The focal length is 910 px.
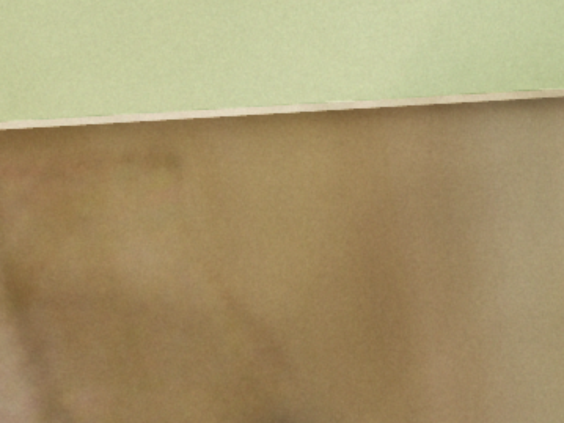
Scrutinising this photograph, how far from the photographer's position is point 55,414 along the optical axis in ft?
0.455

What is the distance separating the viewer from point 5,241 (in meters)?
0.130

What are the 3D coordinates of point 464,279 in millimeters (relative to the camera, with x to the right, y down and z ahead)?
(27, 10, 131)

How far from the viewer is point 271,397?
0.138 meters

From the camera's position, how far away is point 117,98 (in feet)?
0.390

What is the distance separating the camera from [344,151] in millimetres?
126

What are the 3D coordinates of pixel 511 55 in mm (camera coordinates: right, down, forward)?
(30, -20, 117)

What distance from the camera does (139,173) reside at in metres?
0.127

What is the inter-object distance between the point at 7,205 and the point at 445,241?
6.2cm

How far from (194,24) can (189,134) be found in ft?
0.053

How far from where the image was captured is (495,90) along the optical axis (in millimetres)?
118

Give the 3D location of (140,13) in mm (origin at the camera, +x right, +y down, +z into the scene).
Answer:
(-18, -25, 116)

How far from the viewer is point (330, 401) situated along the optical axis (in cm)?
13.8

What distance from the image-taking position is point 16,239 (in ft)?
0.426

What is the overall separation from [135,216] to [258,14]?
0.111 feet
